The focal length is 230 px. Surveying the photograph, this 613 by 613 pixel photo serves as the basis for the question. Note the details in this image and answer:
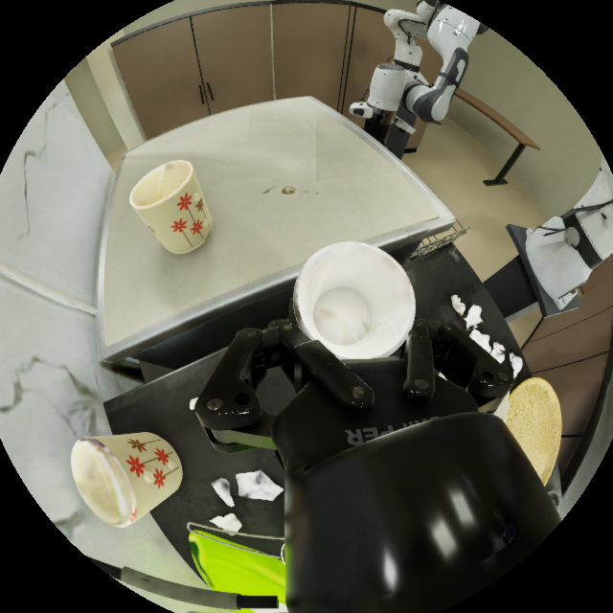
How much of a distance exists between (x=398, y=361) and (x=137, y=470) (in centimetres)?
20.7

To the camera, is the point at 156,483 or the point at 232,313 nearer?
the point at 156,483

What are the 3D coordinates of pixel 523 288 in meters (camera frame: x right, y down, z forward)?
(0.479, -0.039, 0.346)

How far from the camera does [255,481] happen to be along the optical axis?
0.599ft

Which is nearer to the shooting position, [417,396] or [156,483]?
[417,396]

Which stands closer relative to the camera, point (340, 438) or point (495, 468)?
point (495, 468)

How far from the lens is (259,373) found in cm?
11.9

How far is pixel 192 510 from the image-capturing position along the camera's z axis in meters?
0.16

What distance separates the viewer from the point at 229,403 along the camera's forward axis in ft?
0.23

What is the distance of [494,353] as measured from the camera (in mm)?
234

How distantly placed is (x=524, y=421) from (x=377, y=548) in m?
0.38

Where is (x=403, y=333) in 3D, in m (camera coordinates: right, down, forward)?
(0.052, 0.015, 0.116)

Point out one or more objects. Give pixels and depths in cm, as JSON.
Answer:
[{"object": "paper scrap", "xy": [249, 485], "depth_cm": 17.9}, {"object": "small floral cup", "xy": [373, 306], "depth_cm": 15.9}, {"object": "tall floral cup", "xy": [129, 465], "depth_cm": 11.0}]

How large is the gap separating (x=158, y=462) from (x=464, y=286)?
41.7 cm

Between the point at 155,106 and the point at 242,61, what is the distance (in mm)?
567

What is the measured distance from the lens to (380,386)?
0.08 m

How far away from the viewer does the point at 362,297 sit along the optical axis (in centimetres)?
16.5

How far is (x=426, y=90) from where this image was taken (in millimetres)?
328
